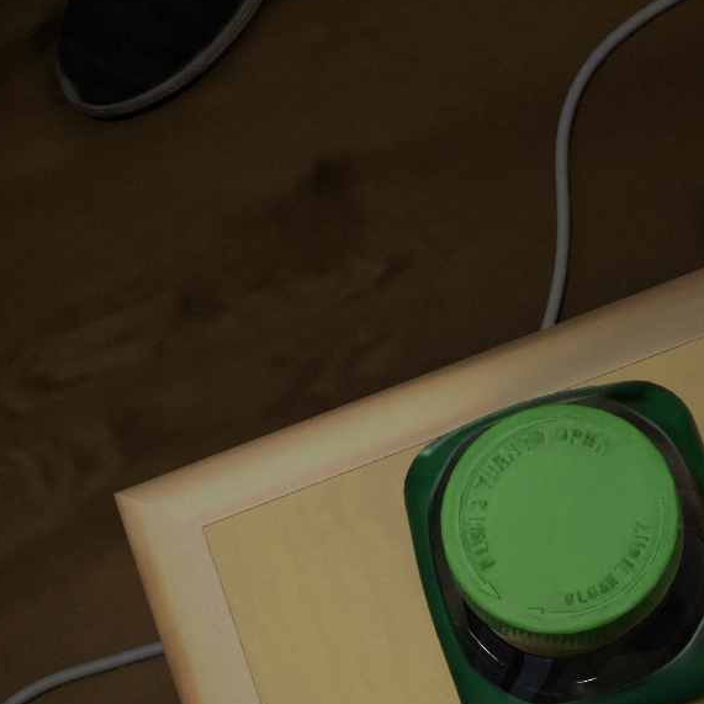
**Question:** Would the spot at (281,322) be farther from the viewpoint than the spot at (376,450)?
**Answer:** Yes

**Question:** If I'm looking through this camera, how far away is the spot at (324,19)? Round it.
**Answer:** It's 1.8 m away.

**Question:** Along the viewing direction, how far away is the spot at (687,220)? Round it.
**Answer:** Its depth is about 1.8 m.

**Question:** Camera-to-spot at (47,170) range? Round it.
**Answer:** 1.8 m from the camera.

